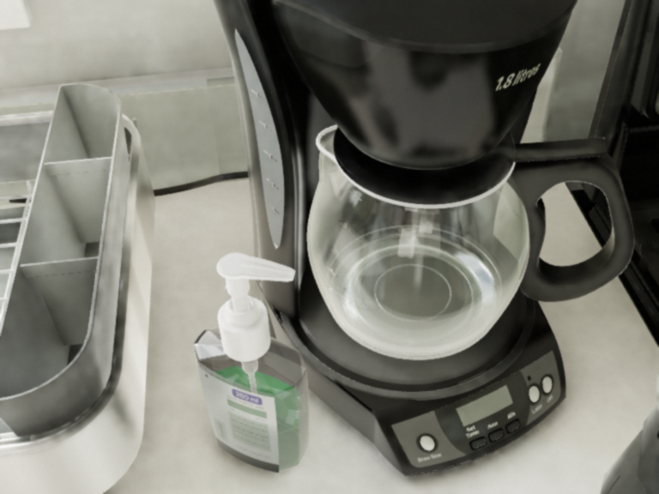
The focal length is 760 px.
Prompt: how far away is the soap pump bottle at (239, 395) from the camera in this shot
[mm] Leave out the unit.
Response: 458

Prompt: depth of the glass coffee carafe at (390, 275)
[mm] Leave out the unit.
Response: 453

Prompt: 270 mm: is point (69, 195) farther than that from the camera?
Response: Yes

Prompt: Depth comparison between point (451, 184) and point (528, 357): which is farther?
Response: point (528, 357)

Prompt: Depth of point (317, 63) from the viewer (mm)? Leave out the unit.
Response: 383

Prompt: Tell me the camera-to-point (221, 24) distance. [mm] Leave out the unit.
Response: 411

